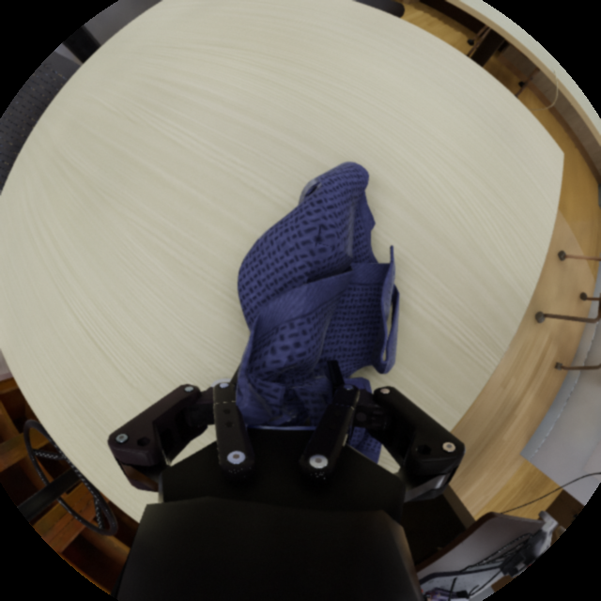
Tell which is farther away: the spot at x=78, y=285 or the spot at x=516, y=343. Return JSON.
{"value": "spot at x=516, y=343"}

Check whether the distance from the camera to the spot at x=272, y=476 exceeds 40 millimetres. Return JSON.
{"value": true}

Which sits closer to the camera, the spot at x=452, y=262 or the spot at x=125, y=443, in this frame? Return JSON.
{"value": "spot at x=125, y=443"}

